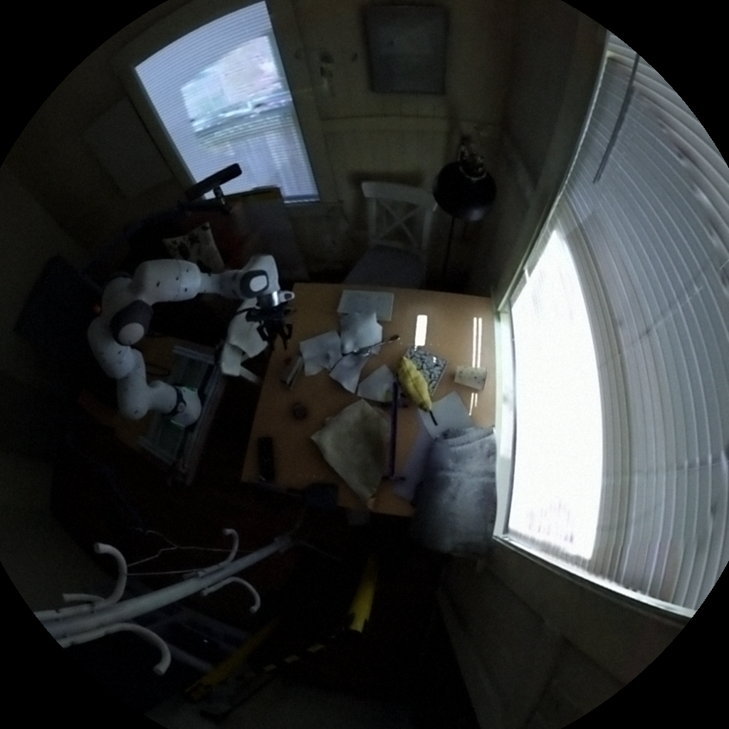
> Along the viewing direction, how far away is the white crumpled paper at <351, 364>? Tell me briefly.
Depth: 107.1 cm.
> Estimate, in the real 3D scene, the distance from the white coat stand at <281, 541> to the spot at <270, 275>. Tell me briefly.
Approximately 108.4 cm.
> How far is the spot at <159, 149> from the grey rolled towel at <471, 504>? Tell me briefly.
roughly 246.1 cm
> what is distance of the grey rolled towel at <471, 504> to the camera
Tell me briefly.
Estimated at 76.3 cm.
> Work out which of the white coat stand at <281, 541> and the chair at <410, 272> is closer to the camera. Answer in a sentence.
The white coat stand is the nearer one.
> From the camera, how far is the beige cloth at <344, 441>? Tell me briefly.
Around 94.4 cm.
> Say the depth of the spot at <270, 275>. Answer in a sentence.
I'd say 86.2 cm.
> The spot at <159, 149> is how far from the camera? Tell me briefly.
Approximately 111.1 cm.
